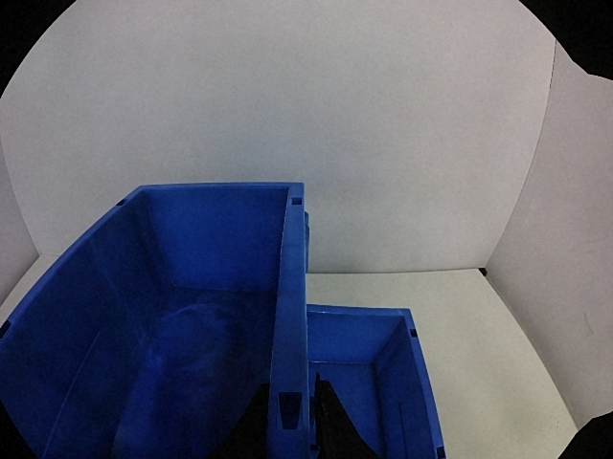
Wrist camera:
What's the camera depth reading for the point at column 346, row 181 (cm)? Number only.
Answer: 39.3
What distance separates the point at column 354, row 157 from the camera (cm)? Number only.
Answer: 37.3
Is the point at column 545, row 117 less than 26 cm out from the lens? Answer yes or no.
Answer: no
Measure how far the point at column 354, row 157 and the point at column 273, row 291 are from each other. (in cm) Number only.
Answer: 23.4
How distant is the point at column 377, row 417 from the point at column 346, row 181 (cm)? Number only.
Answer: 34.1
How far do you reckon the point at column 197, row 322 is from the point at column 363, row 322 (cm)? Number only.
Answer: 17.8
